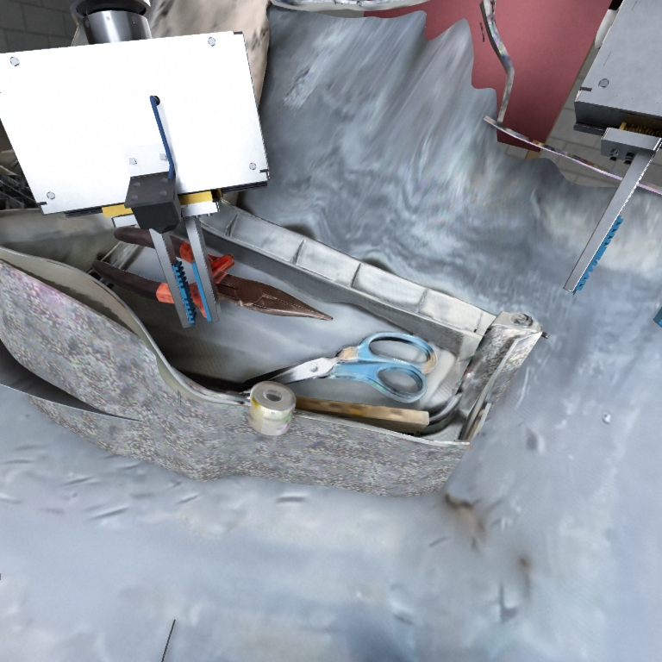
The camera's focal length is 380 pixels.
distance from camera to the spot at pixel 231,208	39.5 cm.
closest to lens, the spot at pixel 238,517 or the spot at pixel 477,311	The spot at pixel 238,517.
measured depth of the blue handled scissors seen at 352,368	34.1 cm.
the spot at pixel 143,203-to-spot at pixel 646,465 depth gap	9.7 cm.
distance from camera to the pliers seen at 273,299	32.8 cm.
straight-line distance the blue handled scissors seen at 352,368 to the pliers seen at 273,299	9.2 cm.
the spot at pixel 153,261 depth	37.1 cm.
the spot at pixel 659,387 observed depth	34.1 cm.
